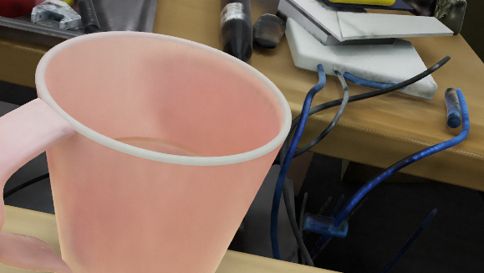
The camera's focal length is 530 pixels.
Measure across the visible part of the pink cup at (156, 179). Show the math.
Physical size ≈ 5.8 cm
Opposite edges: (16, 108), (240, 222)
Apparent size = √((240 - 16)² + (222 - 108)²) = 251 px
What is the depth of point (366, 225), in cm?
149.7
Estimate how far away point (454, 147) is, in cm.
49.8
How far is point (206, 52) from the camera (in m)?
0.157
